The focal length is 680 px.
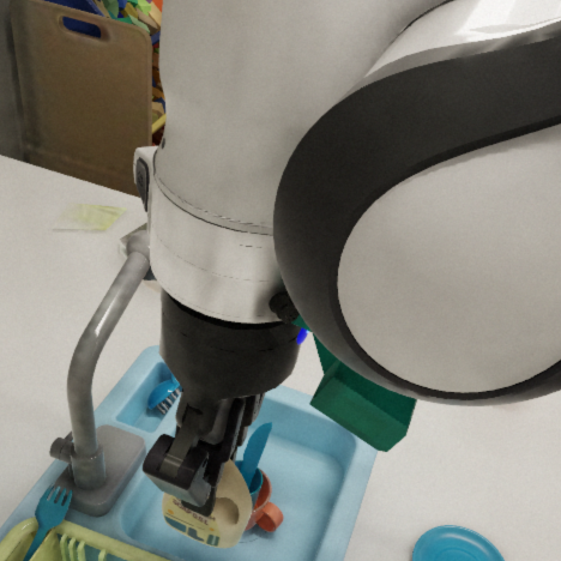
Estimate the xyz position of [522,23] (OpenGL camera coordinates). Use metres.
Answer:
(0.064, 0.066, -0.187)

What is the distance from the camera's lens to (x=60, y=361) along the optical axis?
0.819 m

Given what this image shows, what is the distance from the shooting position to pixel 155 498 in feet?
2.058

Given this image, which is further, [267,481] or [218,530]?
[267,481]

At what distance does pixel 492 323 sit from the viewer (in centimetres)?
15.5

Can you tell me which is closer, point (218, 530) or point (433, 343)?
point (433, 343)

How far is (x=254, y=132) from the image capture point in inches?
9.76

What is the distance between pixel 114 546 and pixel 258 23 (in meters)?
0.429

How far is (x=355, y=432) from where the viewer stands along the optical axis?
28.1 centimetres

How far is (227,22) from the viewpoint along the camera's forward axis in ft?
0.759

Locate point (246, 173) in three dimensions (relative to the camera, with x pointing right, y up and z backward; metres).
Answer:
(-0.012, 0.038, -0.260)

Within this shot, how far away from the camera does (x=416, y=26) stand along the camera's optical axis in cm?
22.1

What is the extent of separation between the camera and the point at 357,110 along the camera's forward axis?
0.532 ft

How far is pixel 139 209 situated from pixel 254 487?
0.607m

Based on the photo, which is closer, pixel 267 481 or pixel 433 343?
pixel 433 343

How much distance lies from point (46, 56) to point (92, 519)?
1.159m

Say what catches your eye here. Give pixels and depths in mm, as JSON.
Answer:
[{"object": "blue plate", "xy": [441, 554], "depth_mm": 657}]

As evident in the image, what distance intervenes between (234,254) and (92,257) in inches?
29.87
